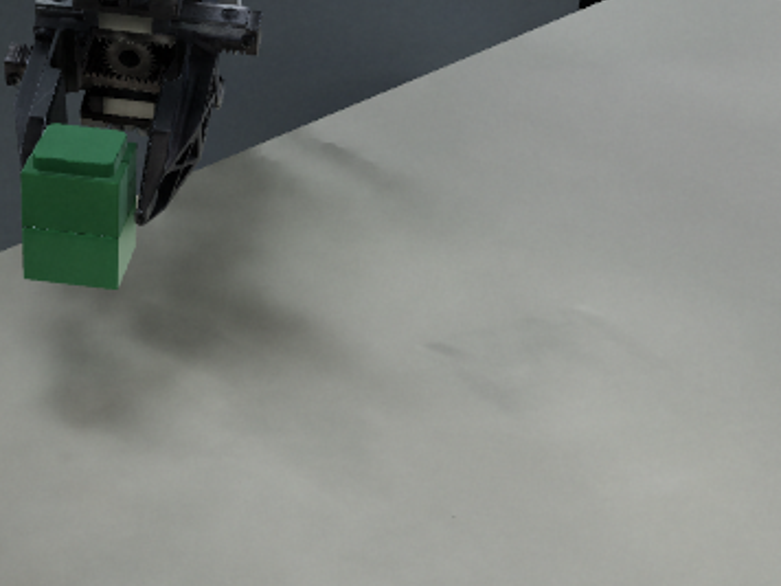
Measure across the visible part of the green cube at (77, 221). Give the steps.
True size ≈ 5.1 cm
Endpoints: (76, 285), (79, 127)
Size in the image = √((79 − 76)² + (285 − 127)²) = 158 px
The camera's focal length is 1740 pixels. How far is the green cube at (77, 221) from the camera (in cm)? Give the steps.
Distance from the camera = focal length × true size ÷ size in the image = 1740 × 5.1 ÷ 158 = 56.2 cm
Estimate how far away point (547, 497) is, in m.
0.546
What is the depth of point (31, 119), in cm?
57.7
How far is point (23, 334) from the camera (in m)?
0.613
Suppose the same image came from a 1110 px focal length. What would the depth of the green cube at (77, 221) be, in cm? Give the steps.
Distance from the camera = focal length × true size ÷ size in the image = 1110 × 5.1 ÷ 158 = 35.8 cm
